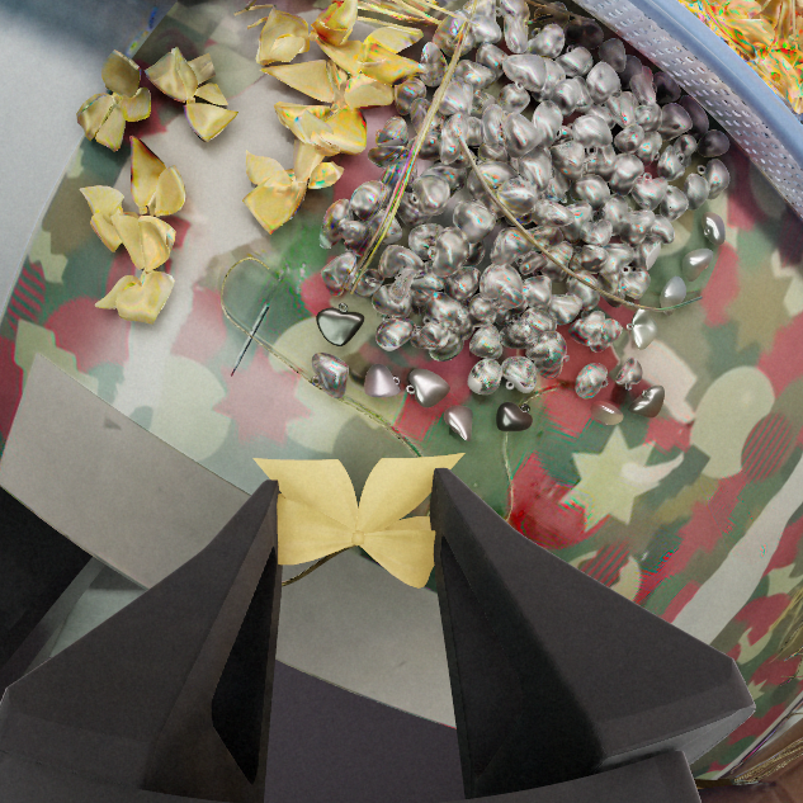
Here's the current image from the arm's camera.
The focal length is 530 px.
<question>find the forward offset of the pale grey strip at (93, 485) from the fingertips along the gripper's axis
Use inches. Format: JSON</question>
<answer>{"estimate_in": 3.3}</answer>
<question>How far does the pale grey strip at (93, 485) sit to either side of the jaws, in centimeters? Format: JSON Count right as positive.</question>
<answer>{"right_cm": -12.1}</answer>
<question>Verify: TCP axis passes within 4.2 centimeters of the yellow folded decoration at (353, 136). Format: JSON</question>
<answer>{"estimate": false}</answer>
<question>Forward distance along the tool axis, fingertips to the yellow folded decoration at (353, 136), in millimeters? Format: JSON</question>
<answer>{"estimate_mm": 113}</answer>
